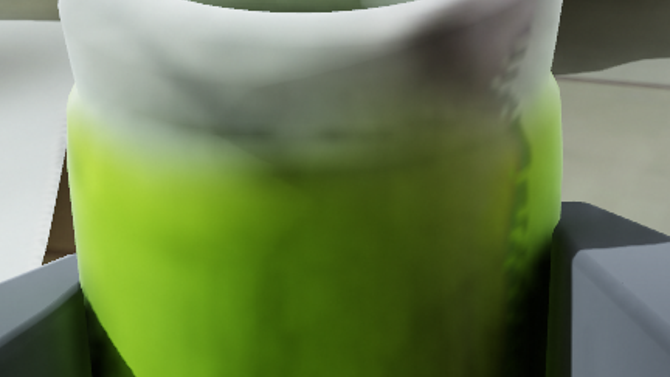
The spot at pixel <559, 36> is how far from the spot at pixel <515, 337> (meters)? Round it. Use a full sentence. The actual distance between the spot at pixel <515, 337> and the spot at pixel <559, 36> is close to 0.22 m.
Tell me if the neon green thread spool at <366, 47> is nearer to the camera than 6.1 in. Yep.
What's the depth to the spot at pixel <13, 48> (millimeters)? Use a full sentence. Along the camera's viewing axis, the spot at pixel <13, 48> is 275 mm out.
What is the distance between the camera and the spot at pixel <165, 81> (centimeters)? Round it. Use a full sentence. The distance between the lens and the spot at pixel <165, 81> is 6 cm.
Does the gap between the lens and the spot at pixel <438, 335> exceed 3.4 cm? Yep.
